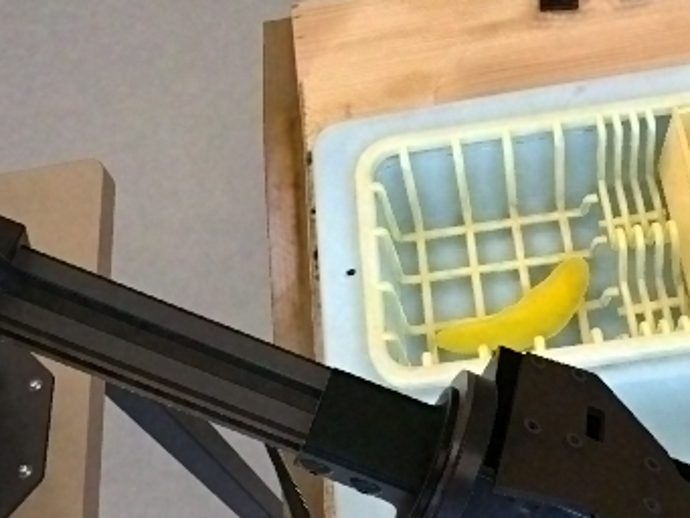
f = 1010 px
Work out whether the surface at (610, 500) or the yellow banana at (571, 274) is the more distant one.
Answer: the yellow banana at (571, 274)
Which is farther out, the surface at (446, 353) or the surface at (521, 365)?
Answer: the surface at (446, 353)
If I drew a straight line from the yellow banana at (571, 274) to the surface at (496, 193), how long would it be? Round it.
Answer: 7cm
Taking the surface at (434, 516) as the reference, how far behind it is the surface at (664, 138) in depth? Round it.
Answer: 26cm
